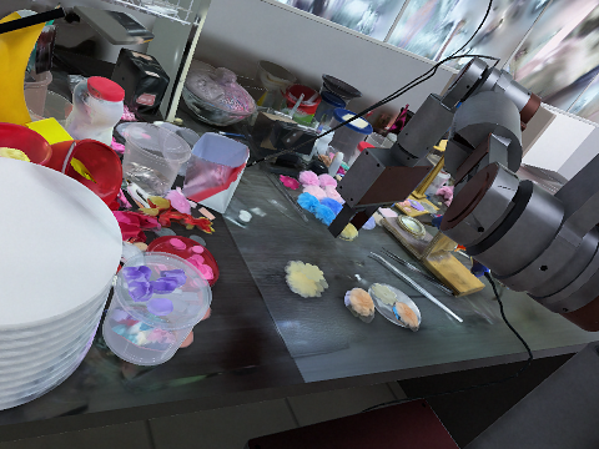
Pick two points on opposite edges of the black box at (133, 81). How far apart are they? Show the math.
True size ~ 11.1 cm
Edges: (112, 74), (165, 92)
Size in pixels = sqrt((165 - 112)**2 + (92 - 74)**2) = 56 px
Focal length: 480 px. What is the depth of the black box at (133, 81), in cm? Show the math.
Distance from the camera = focal length * true size / size in pixels = 480 * 11.1 / 56 = 95.1 cm
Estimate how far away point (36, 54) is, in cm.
72.7
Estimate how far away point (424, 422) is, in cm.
123.9
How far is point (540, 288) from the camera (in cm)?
38.3
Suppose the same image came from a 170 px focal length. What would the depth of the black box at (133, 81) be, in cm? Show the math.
Distance from the camera = focal length * true size / size in pixels = 170 * 11.1 / 56 = 33.7 cm
